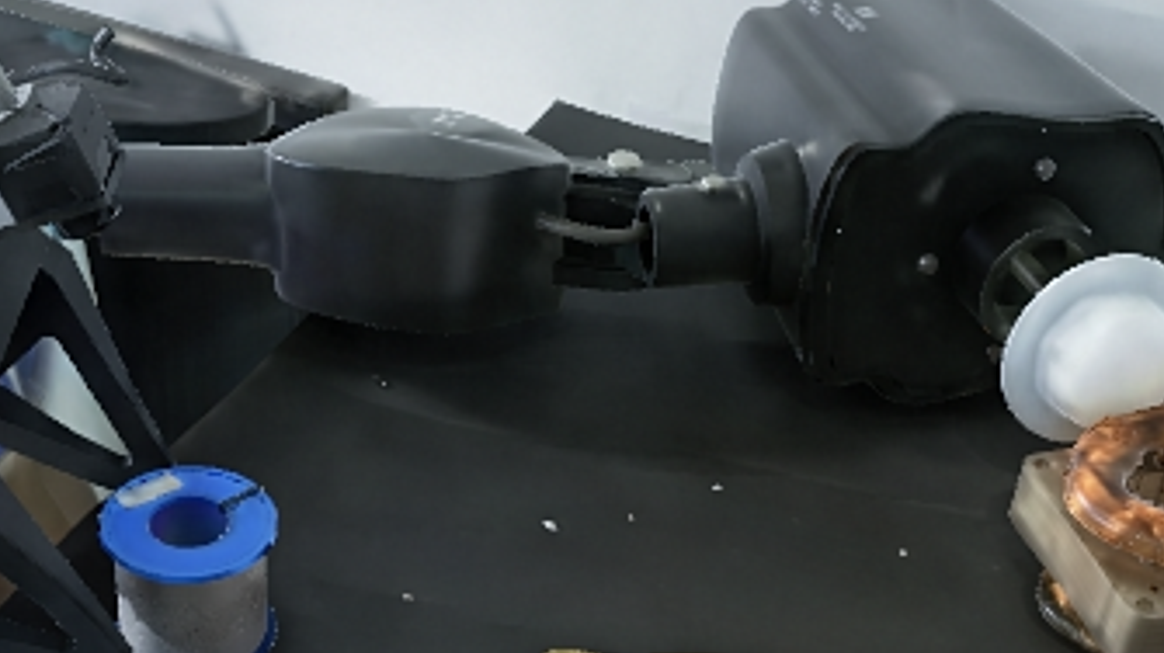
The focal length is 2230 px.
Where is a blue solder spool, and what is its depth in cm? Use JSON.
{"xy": [220, 633], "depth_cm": 62.3}
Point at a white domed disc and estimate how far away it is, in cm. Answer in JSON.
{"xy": [1110, 362], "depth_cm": 65.2}
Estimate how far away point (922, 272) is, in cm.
71.2
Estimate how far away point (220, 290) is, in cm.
98.2
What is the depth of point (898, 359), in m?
0.730
